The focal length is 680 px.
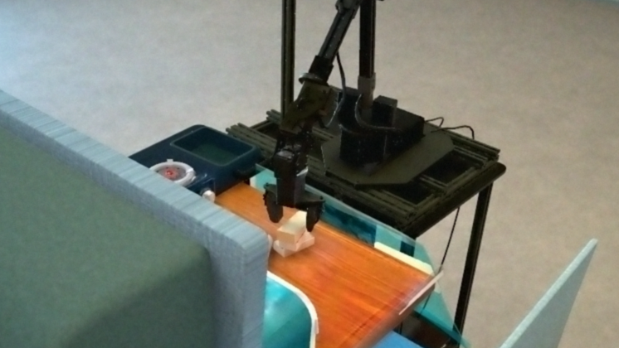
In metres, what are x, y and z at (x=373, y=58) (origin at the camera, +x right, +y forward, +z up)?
(0.111, 1.176, 0.199)

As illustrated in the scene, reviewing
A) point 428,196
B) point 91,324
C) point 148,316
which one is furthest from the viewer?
point 428,196

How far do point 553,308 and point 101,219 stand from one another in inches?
23.20

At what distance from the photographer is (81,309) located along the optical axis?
1.699 feet

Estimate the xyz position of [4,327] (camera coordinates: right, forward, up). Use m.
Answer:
(-0.237, 0.533, -0.120)

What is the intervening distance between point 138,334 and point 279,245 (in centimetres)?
51.3

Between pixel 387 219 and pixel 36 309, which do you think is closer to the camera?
pixel 36 309

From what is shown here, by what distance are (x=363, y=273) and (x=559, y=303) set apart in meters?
0.288

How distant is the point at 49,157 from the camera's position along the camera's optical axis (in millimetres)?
720

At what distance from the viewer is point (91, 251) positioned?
57.9 centimetres

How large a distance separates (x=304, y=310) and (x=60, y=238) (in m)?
0.284

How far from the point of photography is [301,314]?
29.78 inches

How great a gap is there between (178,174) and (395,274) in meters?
0.420

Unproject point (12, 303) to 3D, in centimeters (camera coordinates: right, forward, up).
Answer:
(-23.3, 53.7, -10.2)

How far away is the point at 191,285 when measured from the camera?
592mm

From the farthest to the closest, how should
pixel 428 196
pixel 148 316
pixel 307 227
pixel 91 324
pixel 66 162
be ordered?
pixel 428 196, pixel 307 227, pixel 66 162, pixel 148 316, pixel 91 324

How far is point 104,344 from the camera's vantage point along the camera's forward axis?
21.05 inches

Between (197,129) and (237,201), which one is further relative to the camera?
(197,129)

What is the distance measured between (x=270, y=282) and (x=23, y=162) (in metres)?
0.292

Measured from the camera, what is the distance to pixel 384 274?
1041 mm

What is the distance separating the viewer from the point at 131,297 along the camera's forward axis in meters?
0.541

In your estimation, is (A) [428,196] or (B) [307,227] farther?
(A) [428,196]

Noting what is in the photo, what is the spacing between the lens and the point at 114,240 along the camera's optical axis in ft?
1.946
